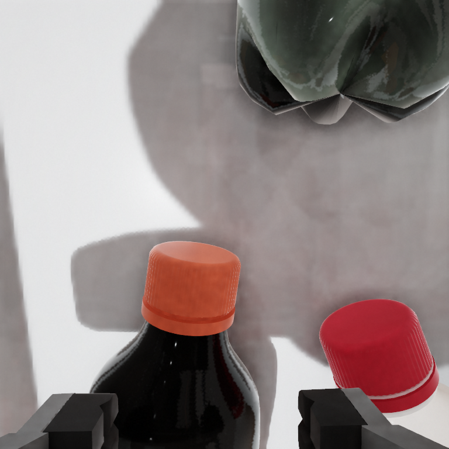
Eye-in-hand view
Q: How should the TCP move, along its own three axes, to reach the surface at (420, 158) in cm?
A: right by 8.1, then up by 7.3, then forward by 4.3
Q: What translation, sideways and vertical only, points the jaws at the surface at (58, 125) in cm?
A: left by 6.2, then up by 8.7
Q: Advance the TCP 3 cm along its approach direction: would it remain short of the surface at (58, 125)?
A: yes
Q: whats the distance gripper tips -> the surface at (223, 314)
Give it in cm.
A: 2.7
